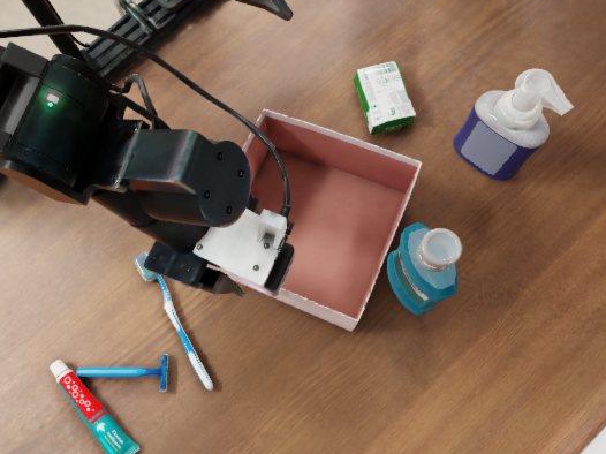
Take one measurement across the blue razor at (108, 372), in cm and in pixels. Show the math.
Physical span ≈ 11.2 cm
Edge pixels: (76, 372), (167, 372)
Span in pixels = 167 − 76 = 91 px
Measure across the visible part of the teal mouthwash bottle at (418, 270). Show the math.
Physical span ≈ 6.7 cm
Edge pixels: (399, 244), (441, 301)
Span in pixels = √((441 − 399)² + (301 − 244)²) = 71 px
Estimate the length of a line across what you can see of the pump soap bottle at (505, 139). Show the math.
Physical span ≈ 7.8 cm
Edge pixels: (468, 116), (530, 155)
Span in pixels = √((530 − 468)² + (155 − 116)²) = 73 px
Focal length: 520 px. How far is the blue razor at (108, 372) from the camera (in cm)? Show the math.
Distance = focal length × physical span / span in pixels = 520 × 11.2 / 91 = 64.0 cm
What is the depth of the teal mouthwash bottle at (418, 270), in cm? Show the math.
Distance = focal length × physical span / span in pixels = 520 × 6.7 / 71 = 49.1 cm
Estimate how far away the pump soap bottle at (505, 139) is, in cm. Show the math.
Distance = focal length × physical span / span in pixels = 520 × 7.8 / 73 = 55.6 cm
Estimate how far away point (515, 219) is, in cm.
62.6
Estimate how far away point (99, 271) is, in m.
0.675
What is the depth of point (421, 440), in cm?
56.7
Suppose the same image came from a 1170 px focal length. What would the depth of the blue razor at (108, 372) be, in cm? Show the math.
Distance = focal length × physical span / span in pixels = 1170 × 11.2 / 91 = 144.0 cm
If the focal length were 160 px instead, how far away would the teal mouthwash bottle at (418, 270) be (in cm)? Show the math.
Distance = focal length × physical span / span in pixels = 160 × 6.7 / 71 = 15.1 cm
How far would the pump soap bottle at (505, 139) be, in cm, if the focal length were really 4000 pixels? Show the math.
Distance = focal length × physical span / span in pixels = 4000 × 7.8 / 73 = 427.4 cm
